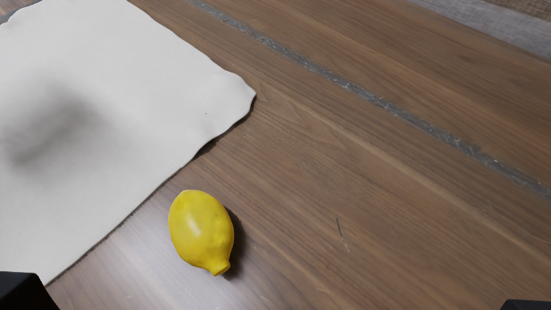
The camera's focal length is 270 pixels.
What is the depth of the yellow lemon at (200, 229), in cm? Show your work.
Real size ≈ 7.3 cm
Endpoints: (200, 190), (200, 268)
Apparent size = 268 - 190 = 78 px
Depth = focal length · real size / apparent size = 270 · 7.3 / 78 = 25.3 cm
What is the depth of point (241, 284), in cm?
27.3
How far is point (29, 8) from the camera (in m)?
0.474
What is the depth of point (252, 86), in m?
0.406
